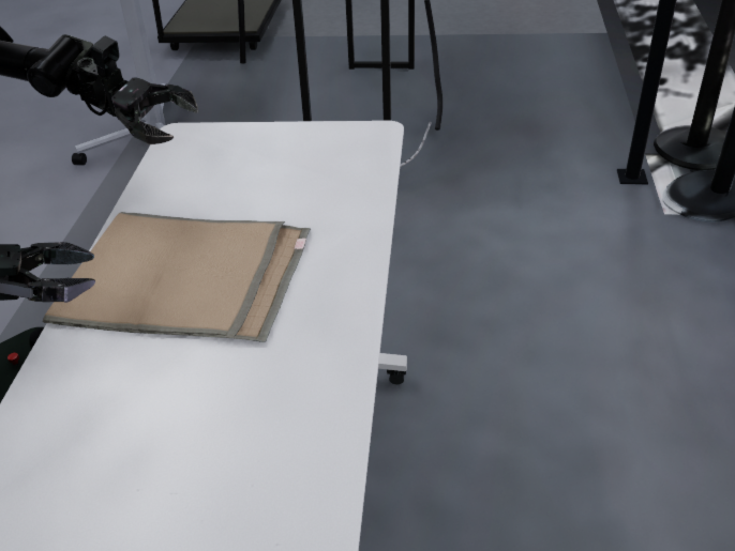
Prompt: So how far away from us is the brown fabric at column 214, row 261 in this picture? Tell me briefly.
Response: Maybe 1.50 m.

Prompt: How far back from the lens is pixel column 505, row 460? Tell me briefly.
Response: Depth: 2.11 m.

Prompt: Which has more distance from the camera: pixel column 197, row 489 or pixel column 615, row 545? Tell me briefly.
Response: Pixel column 615, row 545.

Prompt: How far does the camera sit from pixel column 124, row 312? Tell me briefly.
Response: Maybe 1.39 m.

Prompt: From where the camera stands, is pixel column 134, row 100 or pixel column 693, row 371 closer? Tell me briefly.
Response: Pixel column 134, row 100.

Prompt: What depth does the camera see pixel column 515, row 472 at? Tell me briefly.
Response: Around 2.08 m.

